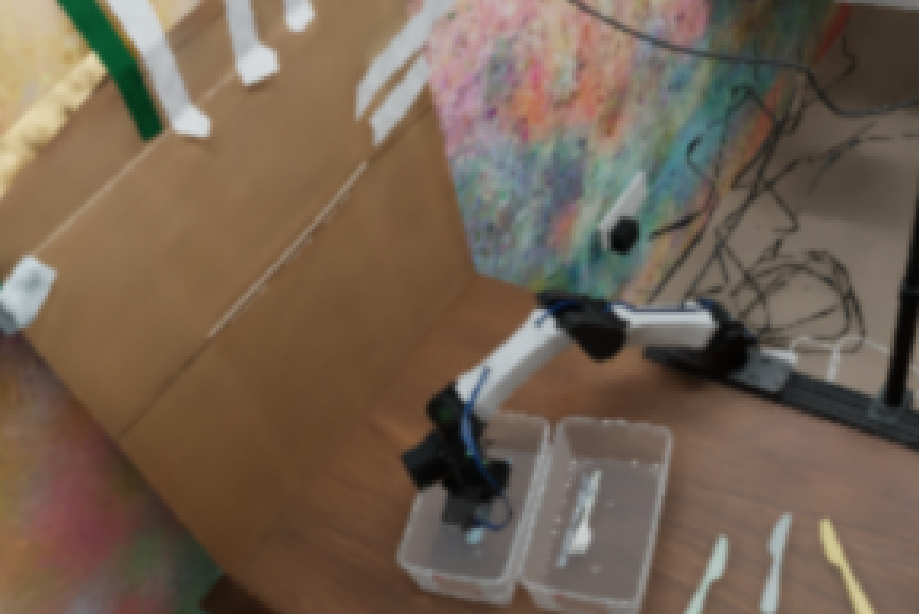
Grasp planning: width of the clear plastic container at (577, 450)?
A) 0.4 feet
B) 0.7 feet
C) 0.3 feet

B

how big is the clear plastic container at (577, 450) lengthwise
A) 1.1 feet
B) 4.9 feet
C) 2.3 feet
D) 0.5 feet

A

